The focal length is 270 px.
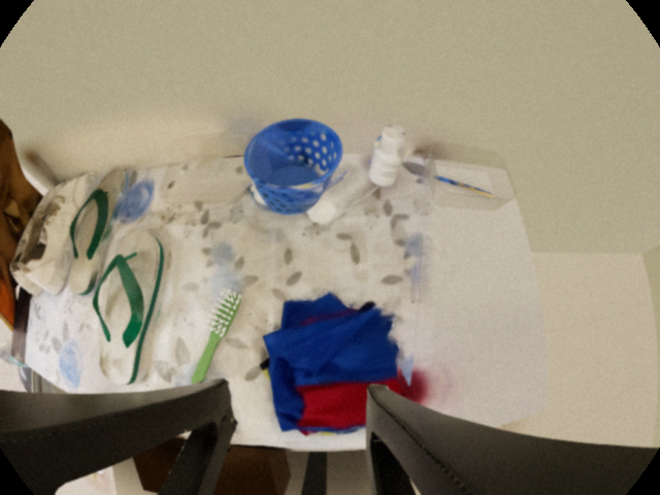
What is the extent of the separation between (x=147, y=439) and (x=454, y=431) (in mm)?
46

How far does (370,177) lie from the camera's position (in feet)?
1.379

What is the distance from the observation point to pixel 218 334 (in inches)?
12.71

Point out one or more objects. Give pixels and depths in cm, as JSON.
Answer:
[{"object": "flip flop", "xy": [110, 197], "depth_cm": 40.4}, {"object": "white bottle", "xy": [387, 144], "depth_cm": 34.5}, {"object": "blue perforated basket", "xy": [312, 154], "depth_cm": 41.2}, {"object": "green brush", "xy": [234, 300], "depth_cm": 34.2}]

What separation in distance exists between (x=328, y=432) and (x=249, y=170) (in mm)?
355

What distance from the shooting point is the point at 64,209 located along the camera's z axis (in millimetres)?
346

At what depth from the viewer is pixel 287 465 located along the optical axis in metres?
0.572

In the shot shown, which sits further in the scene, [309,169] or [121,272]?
[309,169]

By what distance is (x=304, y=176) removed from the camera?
0.426m

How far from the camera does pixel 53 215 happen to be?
12.76 inches

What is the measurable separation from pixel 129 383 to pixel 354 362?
338 mm

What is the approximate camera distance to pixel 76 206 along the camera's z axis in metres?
0.376

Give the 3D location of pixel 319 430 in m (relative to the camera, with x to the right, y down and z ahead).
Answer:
(-0.013, 0.227, 0.276)

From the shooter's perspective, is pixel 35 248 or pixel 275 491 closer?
pixel 35 248

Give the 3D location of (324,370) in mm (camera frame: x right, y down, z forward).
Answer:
(-7, 147, 294)

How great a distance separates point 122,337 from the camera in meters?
0.303

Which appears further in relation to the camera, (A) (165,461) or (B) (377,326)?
(A) (165,461)

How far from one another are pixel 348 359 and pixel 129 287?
1.069 feet
